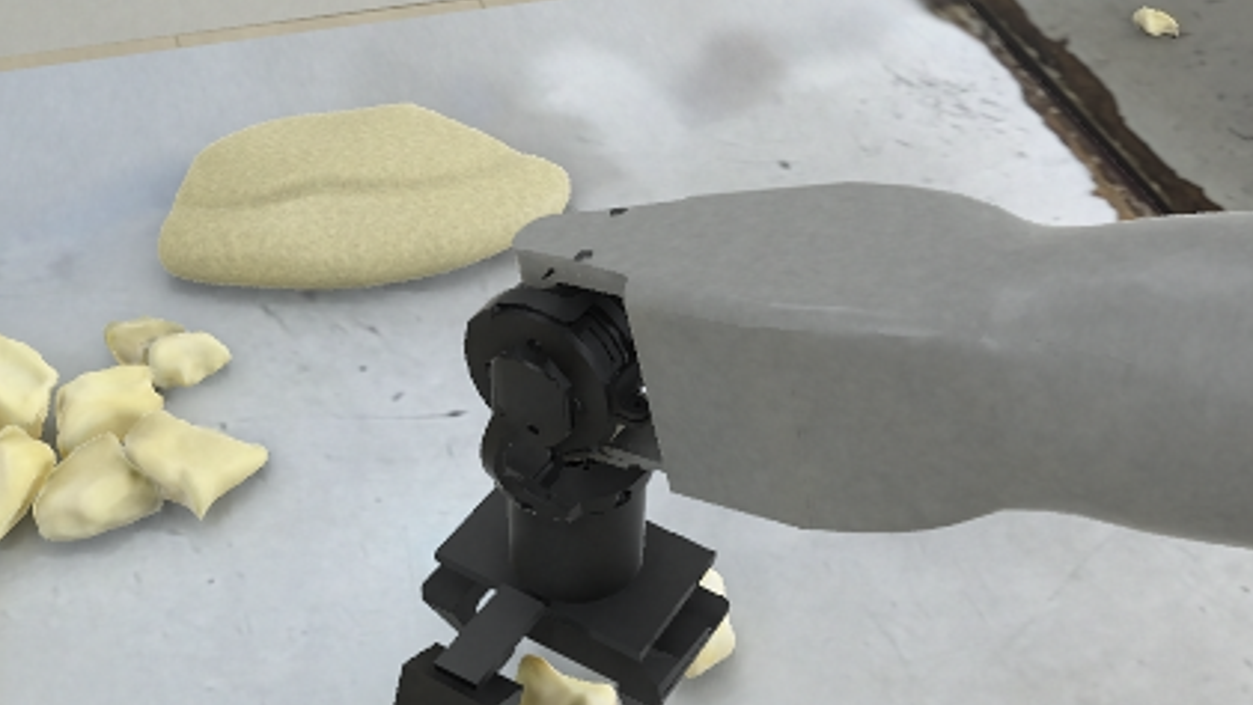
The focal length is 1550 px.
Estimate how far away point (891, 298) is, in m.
0.47
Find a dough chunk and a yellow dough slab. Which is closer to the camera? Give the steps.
Dough chunk: at (165, 450), depth ≈ 83.4 cm
Yellow dough slab: at (281, 227), depth ≈ 97.6 cm
Compare the depths: 83.4 < 97.6
Closer: dough chunk
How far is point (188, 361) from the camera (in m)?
0.92
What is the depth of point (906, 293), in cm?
47.5
